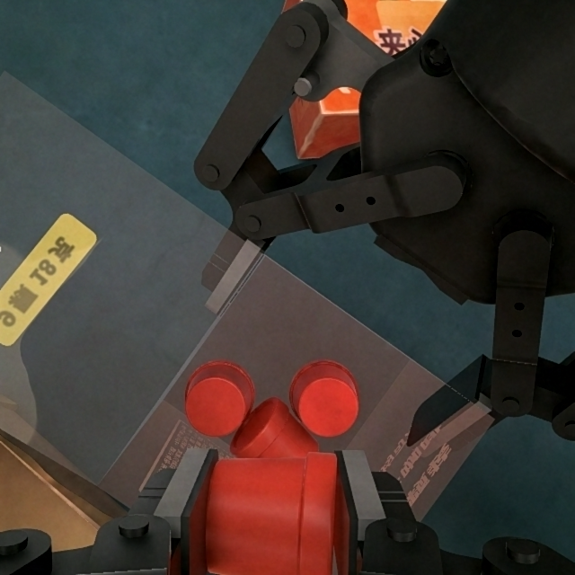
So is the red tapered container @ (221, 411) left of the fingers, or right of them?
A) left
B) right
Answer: A
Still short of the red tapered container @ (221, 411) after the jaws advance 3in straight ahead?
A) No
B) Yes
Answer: B
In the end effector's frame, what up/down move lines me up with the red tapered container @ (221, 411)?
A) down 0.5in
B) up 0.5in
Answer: A
